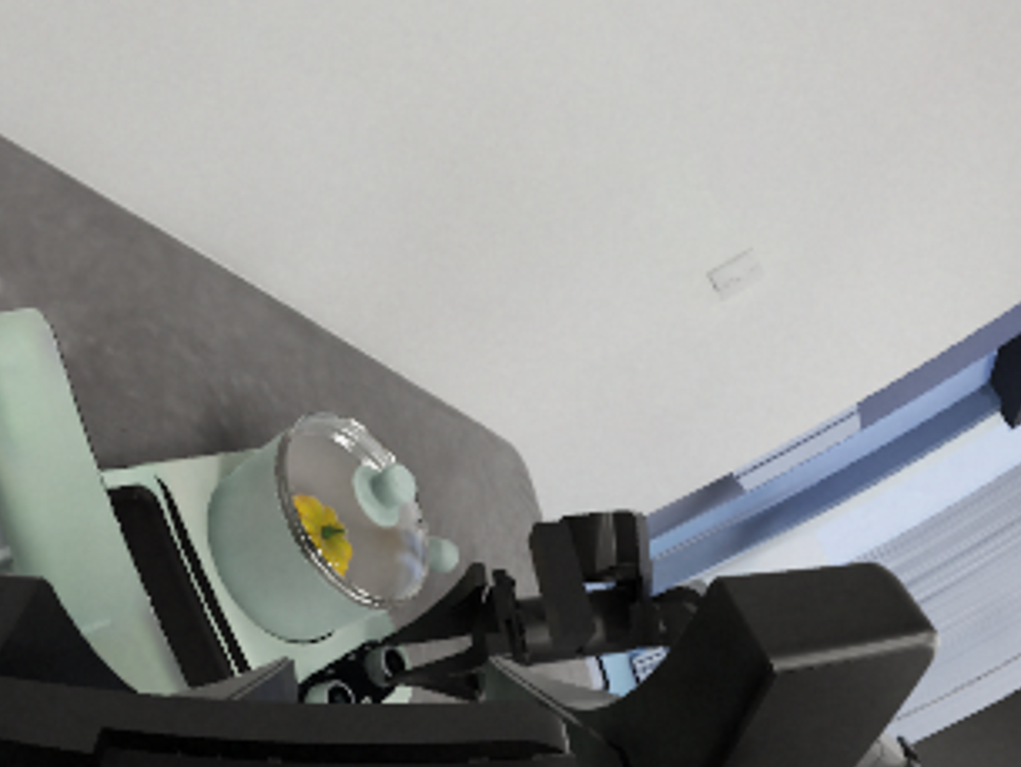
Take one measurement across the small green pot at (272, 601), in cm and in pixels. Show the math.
Physical size ≈ 14.1 cm
Edge pixels: (232, 472), (339, 629)
Size in pixels = √((339 - 232)² + (629 - 472)²) = 190 px
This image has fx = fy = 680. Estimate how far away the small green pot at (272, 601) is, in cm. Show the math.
Distance from the camera = focal length × physical size / size in pixels = 680 × 14.1 / 190 = 50.5 cm
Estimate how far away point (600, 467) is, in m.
1.438
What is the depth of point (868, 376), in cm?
137.2
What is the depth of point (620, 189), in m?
0.794
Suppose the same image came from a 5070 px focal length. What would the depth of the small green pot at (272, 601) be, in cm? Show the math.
Distance from the camera = focal length × physical size / size in pixels = 5070 × 14.1 / 190 = 376.2 cm
